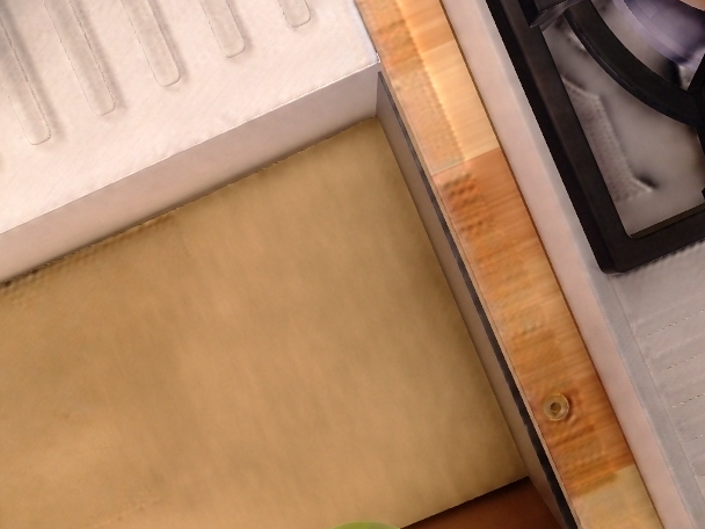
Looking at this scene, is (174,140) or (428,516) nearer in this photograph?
(174,140)

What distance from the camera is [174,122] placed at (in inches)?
8.39

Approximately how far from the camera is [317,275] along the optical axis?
306 millimetres

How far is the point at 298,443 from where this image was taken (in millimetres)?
309

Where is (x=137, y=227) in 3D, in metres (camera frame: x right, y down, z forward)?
(-0.081, -0.014, 0.310)

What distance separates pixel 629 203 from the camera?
20.0cm

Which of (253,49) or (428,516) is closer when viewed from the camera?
(253,49)

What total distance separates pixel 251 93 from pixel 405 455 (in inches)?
6.11

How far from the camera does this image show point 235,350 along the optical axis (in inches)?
12.16

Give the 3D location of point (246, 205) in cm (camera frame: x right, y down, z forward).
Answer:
(-4.0, -2.2, 30.7)

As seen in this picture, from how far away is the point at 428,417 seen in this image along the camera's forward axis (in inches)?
12.01

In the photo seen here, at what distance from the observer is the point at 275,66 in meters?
0.212

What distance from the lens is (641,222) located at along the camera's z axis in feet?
0.658

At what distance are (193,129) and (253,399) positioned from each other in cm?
12.9

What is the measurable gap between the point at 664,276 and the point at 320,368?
14.2cm

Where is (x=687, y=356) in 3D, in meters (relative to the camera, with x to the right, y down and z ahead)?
(0.082, 0.023, 0.202)

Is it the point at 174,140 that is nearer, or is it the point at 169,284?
the point at 174,140

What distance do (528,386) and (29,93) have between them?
0.492ft

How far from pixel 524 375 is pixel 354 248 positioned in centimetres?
10.6

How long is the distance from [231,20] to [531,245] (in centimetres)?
9.7

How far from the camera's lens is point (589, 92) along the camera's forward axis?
19.9 centimetres
